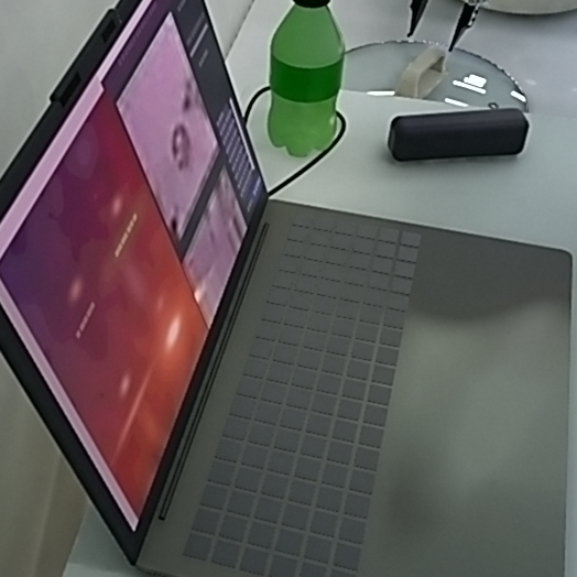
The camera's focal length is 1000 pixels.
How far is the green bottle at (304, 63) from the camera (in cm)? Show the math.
True size ~ 6.4 cm
Endpoints: (269, 62), (343, 65)
Size in the image = sqrt((343 - 269)**2 + (65 - 62)**2) = 74 px
Distance = focal length * true size / size in the image = 1000 * 6.4 / 74 = 86.5 cm
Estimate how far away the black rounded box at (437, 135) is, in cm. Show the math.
True size ~ 12.5 cm
Endpoints: (387, 139), (528, 130)
Size in the image = sqrt((528 - 387)**2 + (139 - 130)**2) = 141 px
Distance = focal length * true size / size in the image = 1000 * 12.5 / 141 = 88.7 cm
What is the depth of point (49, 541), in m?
1.051
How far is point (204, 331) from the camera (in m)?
0.722
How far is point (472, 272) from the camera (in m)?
0.793
